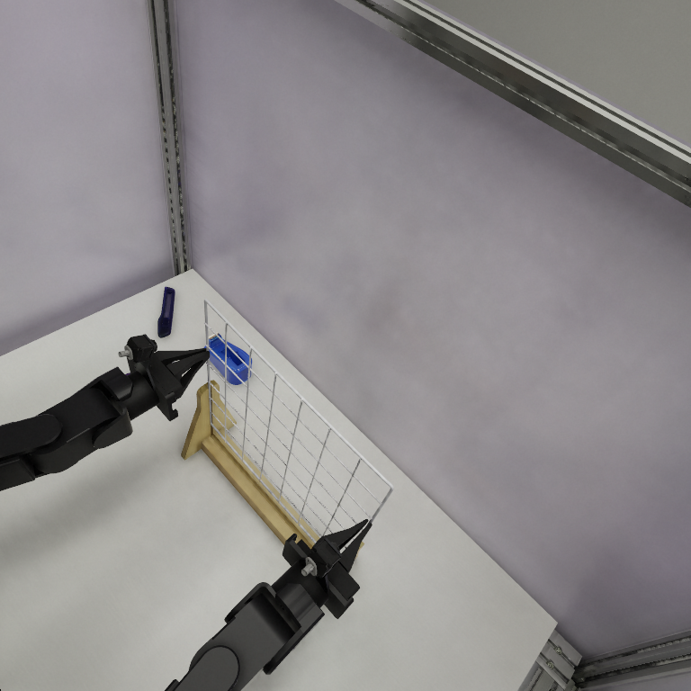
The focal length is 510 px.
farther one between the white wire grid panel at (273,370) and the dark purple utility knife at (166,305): dark purple utility knife
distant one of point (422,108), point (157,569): point (157,569)
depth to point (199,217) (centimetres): 113
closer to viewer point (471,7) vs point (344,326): point (344,326)
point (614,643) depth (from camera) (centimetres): 83
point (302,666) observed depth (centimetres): 80
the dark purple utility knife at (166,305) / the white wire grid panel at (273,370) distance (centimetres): 65
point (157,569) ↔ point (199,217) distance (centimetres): 71
